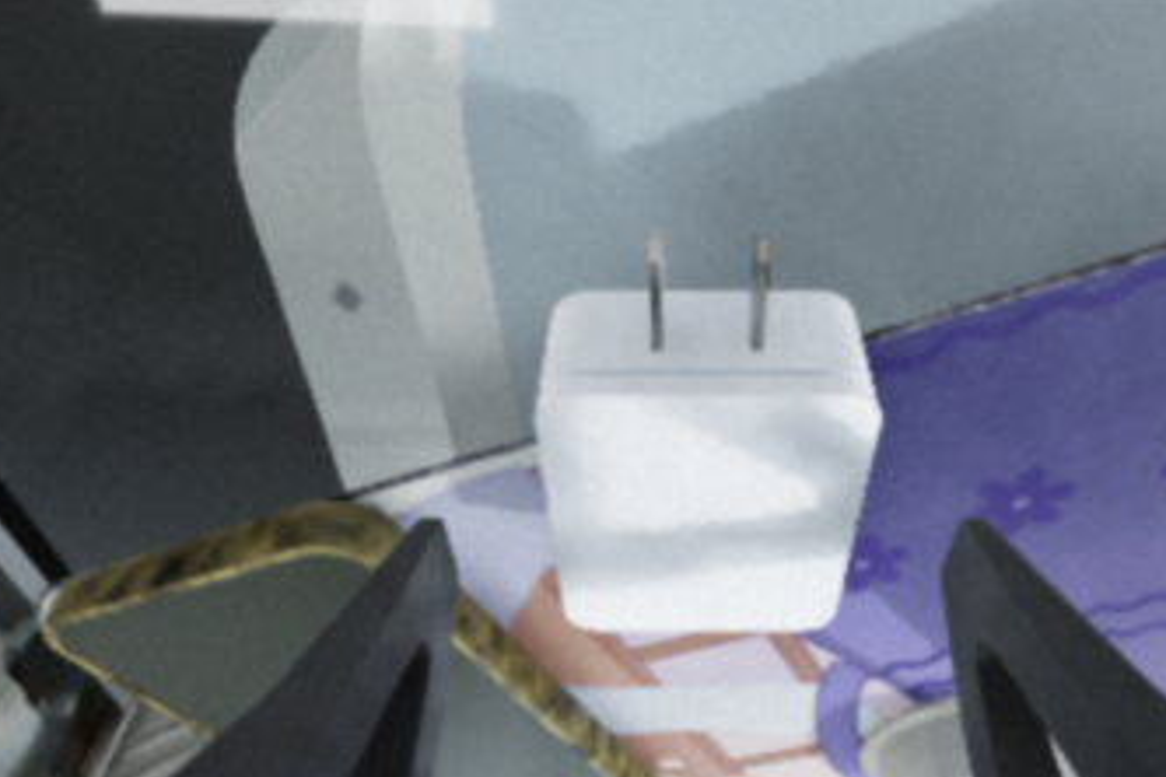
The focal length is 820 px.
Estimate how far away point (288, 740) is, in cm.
7.3
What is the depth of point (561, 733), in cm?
18.8
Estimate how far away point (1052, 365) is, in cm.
12.9
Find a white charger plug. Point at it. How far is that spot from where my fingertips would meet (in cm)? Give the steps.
Where the fingertips would meet: at (701, 546), depth ≈ 11.5 cm
White charger plug: at (709, 470), depth ≈ 11.1 cm
Ahead = object depth − fingertip depth = 11.1 − 11.5 = -0.4 cm
Right of the fingertips ≈ 0.1 cm
Down from the fingertips ≈ -1.0 cm
Straight-line distance = √(ahead² + right² + down²) = √((-0.4)² + 0.1² + (-1.0)²) = 1.1 cm
